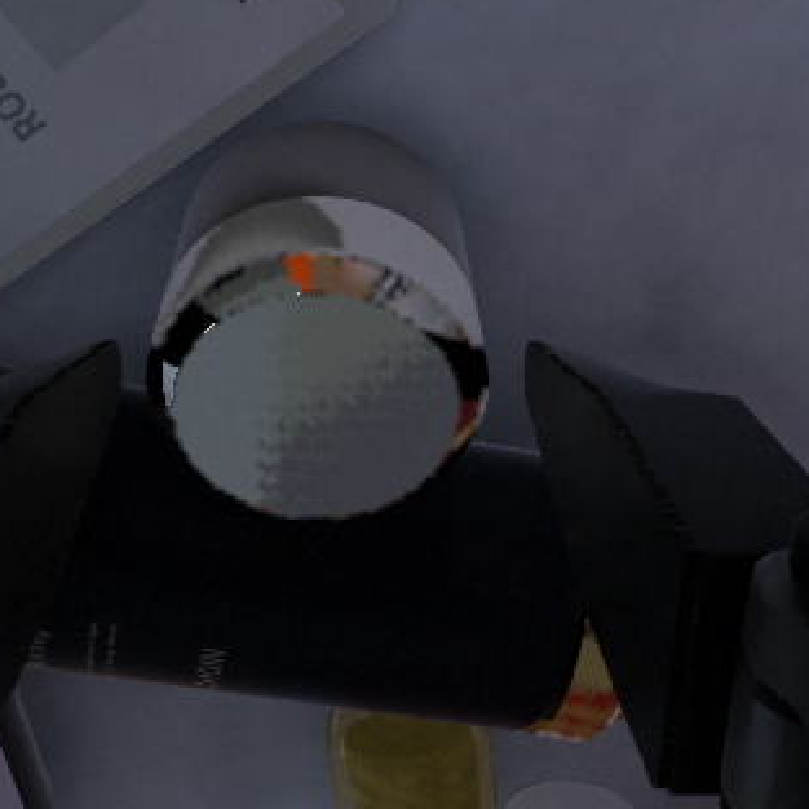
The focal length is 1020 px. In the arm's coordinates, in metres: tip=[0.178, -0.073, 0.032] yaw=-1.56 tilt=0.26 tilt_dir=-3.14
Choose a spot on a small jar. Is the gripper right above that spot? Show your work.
Small jar: at (316, 151)
Where the gripper would land: (323, 348)
Error right in the picture ~ -0.001 m
Error up in the picture ~ 0.022 m
Picture right, in the arm's axes = (cos(yaw), sin(yaw)) = (cos(-1.56), sin(-1.56)) = (0.011, -1.000)
Picture up, in the arm's axes = (-sin(yaw), cos(yaw)) = (1.000, 0.011)
Move = error right * picture right + error up * picture up = -0.001 * (0.011, -1.000) + 0.022 * (1.000, 0.011) = (0.022, 0.001) m
Target = tip + move = (0.178, -0.073) + (0.022, 0.001) = (0.200, -0.072) m
Distance to move = sqrt(0.022**2 + 0.001**2) = 0.022 m
Lined up (within 0.02 m)? 0.022 >= 0.02, so no
